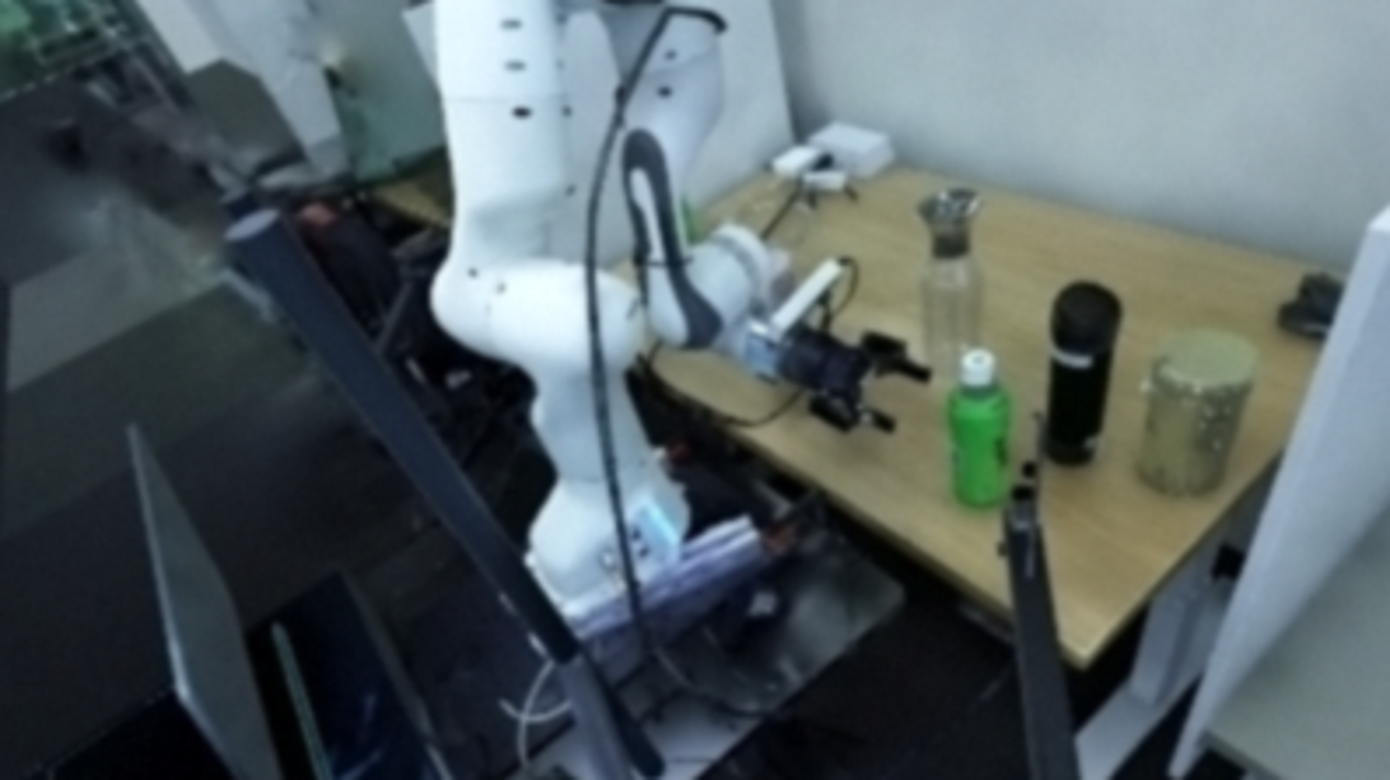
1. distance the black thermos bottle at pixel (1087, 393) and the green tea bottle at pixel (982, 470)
14.1 cm
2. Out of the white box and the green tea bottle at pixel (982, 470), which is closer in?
the green tea bottle
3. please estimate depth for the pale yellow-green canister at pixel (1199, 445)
81.2 cm
